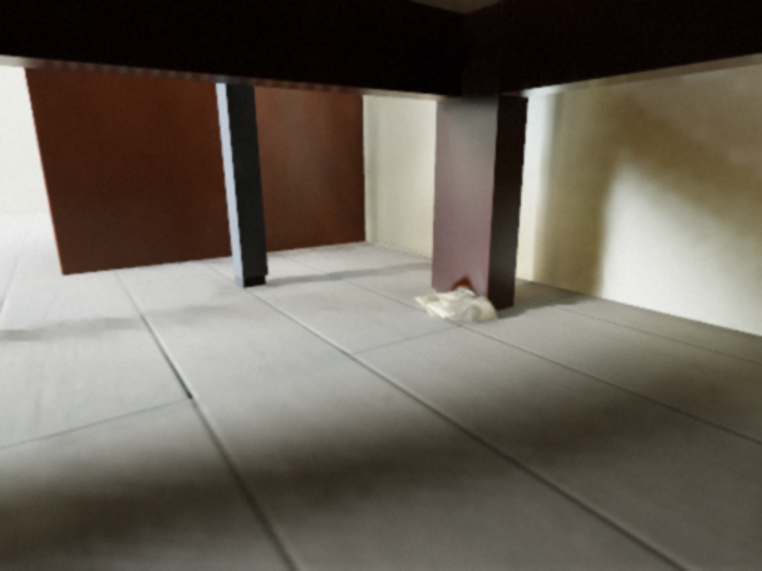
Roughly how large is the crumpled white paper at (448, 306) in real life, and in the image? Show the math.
True size ≈ 9.4 cm
Endpoints: (422, 306), (493, 306)
Size in the image = 493 - 422 = 71 px
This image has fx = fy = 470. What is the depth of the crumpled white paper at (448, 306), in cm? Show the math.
Distance = focal length · true size / size in the image = 470 · 9.4 / 71 = 62.2 cm
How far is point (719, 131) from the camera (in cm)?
52.3
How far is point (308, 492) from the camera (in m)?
0.279
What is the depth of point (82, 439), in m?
0.336
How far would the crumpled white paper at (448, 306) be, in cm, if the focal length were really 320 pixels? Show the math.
Distance = focal length · true size / size in the image = 320 · 9.4 / 71 = 42.4 cm
